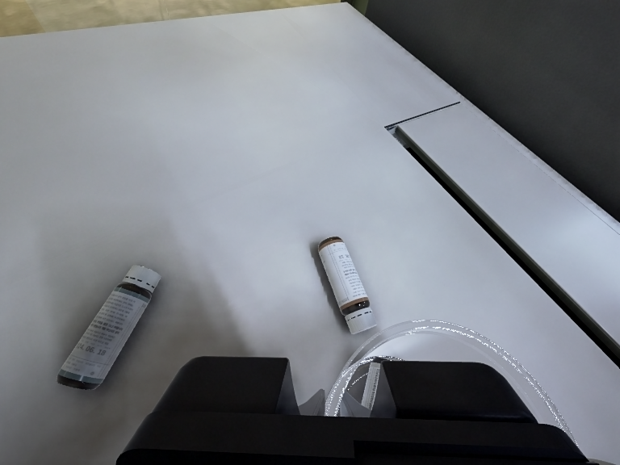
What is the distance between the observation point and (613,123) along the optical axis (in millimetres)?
295

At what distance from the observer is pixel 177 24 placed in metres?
0.40

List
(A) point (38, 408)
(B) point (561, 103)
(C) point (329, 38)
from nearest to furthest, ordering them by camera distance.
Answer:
(A) point (38, 408) < (B) point (561, 103) < (C) point (329, 38)

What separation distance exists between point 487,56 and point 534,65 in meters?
0.06

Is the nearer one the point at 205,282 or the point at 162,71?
the point at 205,282

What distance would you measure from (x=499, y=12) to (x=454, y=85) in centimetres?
9.7

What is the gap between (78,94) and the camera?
0.30 m

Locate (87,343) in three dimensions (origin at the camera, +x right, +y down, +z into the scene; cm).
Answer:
(-13.8, 6.9, 16.2)

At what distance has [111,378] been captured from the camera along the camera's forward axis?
175 millimetres

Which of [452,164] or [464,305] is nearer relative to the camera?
[464,305]

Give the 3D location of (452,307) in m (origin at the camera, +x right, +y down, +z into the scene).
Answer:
(0.127, 0.066, 0.233)

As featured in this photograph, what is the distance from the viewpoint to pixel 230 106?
12.83 inches

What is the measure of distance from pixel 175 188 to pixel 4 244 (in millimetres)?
133

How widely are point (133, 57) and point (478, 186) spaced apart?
47.1 centimetres

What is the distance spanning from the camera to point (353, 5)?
1516 mm

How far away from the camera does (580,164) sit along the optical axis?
0.33 meters

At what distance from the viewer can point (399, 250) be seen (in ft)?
0.83

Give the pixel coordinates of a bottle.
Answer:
[103,345]
